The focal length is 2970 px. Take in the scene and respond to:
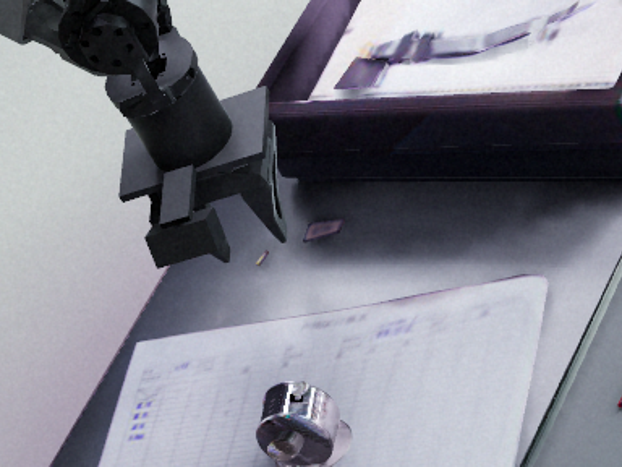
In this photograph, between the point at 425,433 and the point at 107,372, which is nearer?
the point at 425,433

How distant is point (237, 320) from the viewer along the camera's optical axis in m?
1.984

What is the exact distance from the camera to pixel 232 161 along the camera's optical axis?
189.4cm

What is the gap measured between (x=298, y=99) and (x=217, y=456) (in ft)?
0.953

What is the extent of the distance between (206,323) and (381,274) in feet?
0.412

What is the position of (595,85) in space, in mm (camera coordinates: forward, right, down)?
(1919, 184, -96)

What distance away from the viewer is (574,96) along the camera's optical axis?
188.5cm

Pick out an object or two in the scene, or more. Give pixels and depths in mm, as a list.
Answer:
- small flat purple rectangle [321,231]: 2015 mm
- silver metal cylinder [311,440]: 1823 mm

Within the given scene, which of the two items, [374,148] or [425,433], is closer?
[425,433]

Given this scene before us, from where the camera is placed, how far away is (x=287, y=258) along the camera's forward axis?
6.602 ft

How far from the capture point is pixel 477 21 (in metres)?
2.024

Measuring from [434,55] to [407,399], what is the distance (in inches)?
10.75

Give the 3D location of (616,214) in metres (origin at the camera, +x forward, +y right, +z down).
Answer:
(1.915, 0.197, -0.012)

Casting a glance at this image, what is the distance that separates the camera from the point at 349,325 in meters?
1.932

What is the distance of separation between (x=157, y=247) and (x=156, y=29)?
137 millimetres

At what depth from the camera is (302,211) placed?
204.5 cm

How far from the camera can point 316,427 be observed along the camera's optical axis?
1815mm
